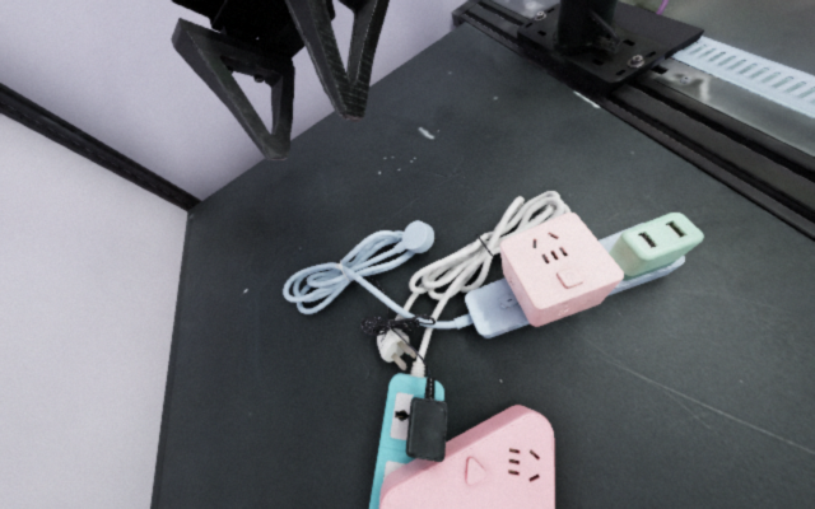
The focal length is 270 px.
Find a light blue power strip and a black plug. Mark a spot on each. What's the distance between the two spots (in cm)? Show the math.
Light blue power strip: pixel (503, 306), depth ~ 24.3 cm
Black plug: pixel (424, 424), depth ~ 18.1 cm
Gap across the image ~ 10.2 cm
Depth gap = 24.3 - 18.1 = 6.2 cm
Straight-line distance = sqrt(gap across the image**2 + depth gap**2) = sqrt(10.2**2 + 6.2**2) = 11.9 cm
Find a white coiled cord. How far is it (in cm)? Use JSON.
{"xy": [445, 298], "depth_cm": 27.6}
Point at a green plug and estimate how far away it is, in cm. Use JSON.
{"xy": [670, 229], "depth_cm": 18.2}
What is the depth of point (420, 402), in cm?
18.6
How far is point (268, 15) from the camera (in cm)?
16.3
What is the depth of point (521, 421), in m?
0.197
